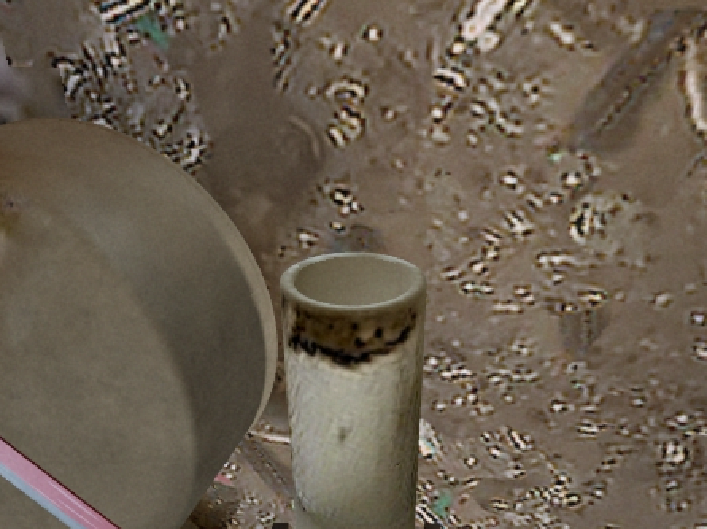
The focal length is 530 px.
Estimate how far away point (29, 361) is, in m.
0.174
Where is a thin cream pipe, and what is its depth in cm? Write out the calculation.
Location: (367, 523)
Opposite edges: (290, 445), (419, 445)
Span in the image = 419 - 290 = 129 px
True span ≈ 2.5 cm
Depth = focal length * true span / span in the image = 530 * 2.5 / 129 = 10.3 cm
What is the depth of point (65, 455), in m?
0.188
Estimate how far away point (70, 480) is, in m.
0.193
